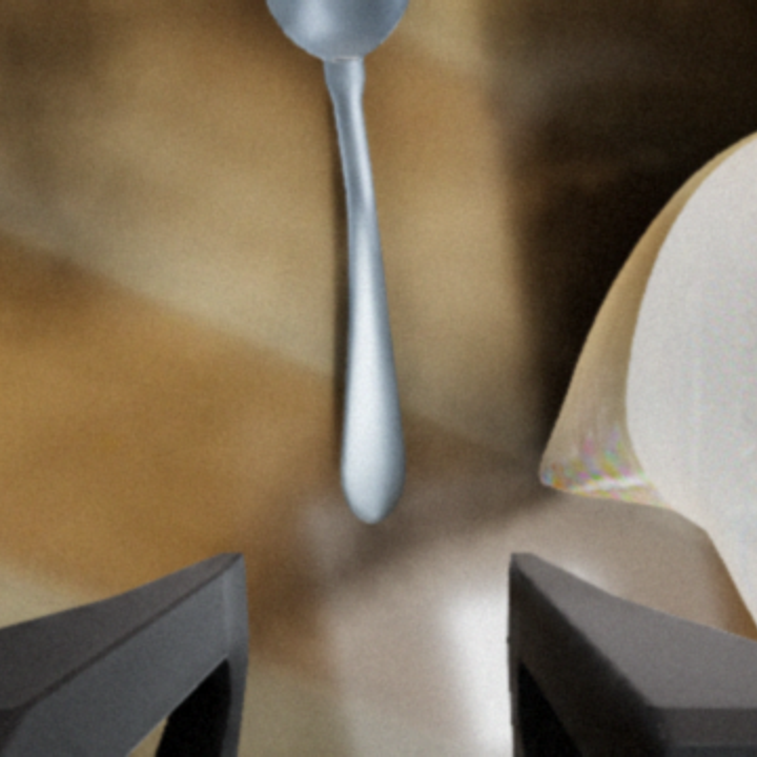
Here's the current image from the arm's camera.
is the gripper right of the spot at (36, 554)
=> Yes
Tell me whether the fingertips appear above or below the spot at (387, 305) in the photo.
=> In the photo, the fingertips are below the spot at (387, 305).
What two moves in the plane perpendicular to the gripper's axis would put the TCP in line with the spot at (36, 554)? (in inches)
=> It's 2.8 inches left and 1.7 inches down in the gripper's frame.
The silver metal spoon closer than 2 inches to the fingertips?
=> No
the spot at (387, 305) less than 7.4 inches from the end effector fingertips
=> Yes
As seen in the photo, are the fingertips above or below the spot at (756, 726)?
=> The fingertips appear above the spot at (756, 726) in the photo.
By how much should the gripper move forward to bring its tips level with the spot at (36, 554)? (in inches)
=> Looks like 3.6 inches.
